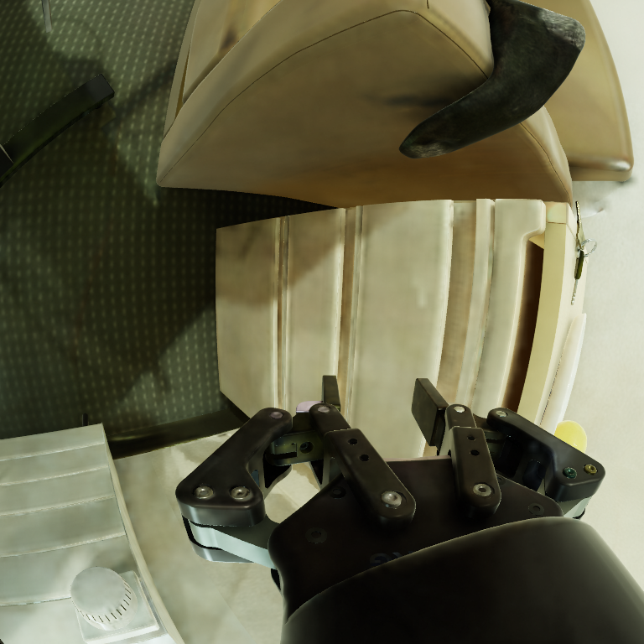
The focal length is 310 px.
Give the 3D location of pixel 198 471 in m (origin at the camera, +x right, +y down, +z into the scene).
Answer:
(-0.035, 0.043, 0.078)

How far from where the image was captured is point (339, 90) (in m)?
0.212

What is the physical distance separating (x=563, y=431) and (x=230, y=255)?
2.067 ft

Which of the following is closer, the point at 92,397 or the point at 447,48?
the point at 447,48

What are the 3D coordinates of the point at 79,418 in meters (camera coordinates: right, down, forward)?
(-0.583, 0.230, 0.573)

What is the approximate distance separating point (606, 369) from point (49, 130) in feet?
4.350

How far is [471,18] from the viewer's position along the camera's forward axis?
0.404 ft

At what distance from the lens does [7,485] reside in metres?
0.249

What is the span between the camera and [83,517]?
260 millimetres

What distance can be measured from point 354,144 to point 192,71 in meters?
0.298

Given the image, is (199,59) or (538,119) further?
(199,59)

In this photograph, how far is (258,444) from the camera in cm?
9.5

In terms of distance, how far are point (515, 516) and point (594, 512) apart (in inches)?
26.44

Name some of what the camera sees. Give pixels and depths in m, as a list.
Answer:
- drawer (241, 366): 0.614 m
- dark sock (513, 83): 0.147 m
- white plate (556, 408): 0.234 m
- keys (579, 258): 0.251 m

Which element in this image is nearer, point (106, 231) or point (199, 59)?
point (199, 59)

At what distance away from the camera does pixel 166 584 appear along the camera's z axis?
0.295m

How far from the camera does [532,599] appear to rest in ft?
0.070

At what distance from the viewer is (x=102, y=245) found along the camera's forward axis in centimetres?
56.1
